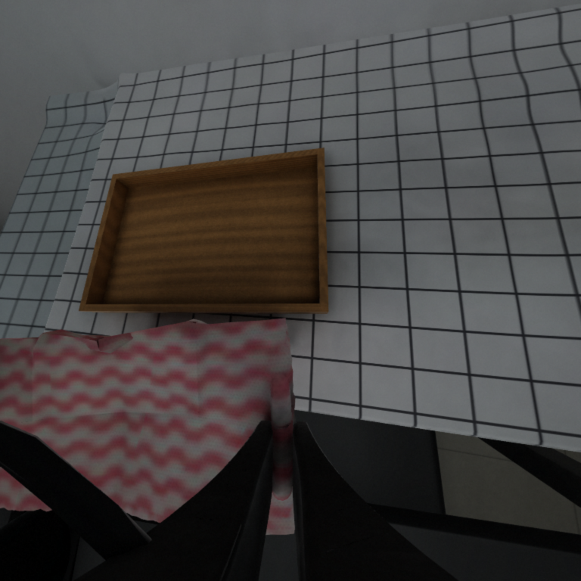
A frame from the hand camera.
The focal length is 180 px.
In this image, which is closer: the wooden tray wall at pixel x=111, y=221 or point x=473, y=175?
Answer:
point x=473, y=175
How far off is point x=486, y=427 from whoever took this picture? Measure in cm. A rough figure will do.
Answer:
~16 centimetres
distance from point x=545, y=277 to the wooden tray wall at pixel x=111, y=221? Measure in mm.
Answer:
~497 millimetres
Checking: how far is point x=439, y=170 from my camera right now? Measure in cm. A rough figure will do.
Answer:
~21 centimetres
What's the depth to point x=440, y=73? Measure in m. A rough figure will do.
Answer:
~0.24 metres
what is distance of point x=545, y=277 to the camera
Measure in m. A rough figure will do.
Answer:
~0.17 metres
